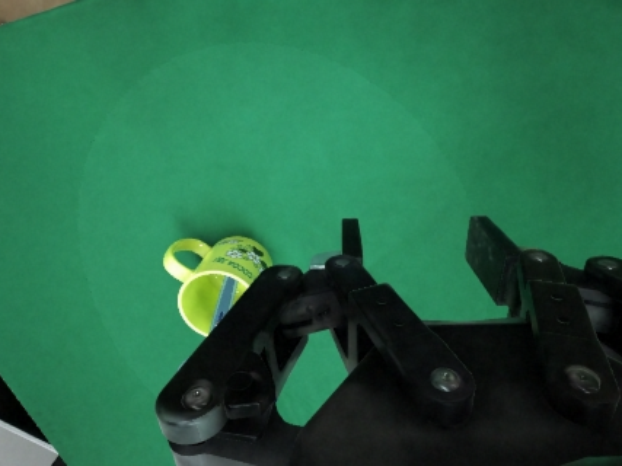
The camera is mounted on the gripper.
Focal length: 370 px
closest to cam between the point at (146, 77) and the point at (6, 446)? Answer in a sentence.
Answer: I'd say the point at (146, 77).
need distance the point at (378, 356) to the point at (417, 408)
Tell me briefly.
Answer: 0.7 inches or so.
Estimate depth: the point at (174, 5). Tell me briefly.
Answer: Roughly 15.0 inches.
